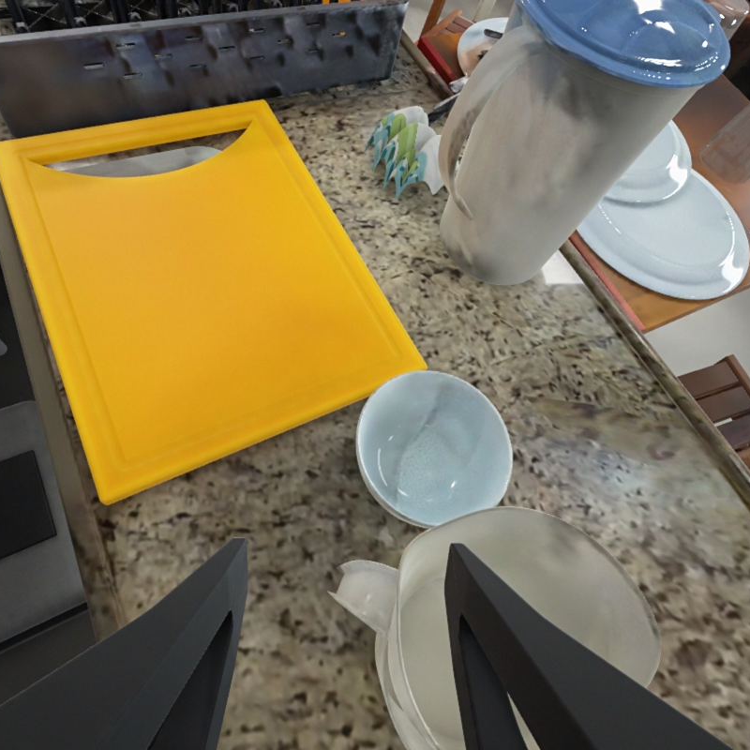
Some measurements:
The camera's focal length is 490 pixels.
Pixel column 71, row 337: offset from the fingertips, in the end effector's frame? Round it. Left 24 cm, down 5 cm, forward 32 cm.
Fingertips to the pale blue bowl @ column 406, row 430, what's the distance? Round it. 34 cm.
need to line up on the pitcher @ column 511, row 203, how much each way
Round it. Right 14 cm, up 5 cm.
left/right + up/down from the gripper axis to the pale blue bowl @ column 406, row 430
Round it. Right 5 cm, down 13 cm.
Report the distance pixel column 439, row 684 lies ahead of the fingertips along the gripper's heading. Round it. 13 cm.
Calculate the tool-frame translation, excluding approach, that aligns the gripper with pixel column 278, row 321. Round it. Left 7 cm, down 5 cm.
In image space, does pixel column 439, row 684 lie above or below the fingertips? Below.
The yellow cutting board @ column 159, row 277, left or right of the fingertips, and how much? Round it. Left 18 cm.
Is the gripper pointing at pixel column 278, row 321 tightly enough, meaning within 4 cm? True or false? False.
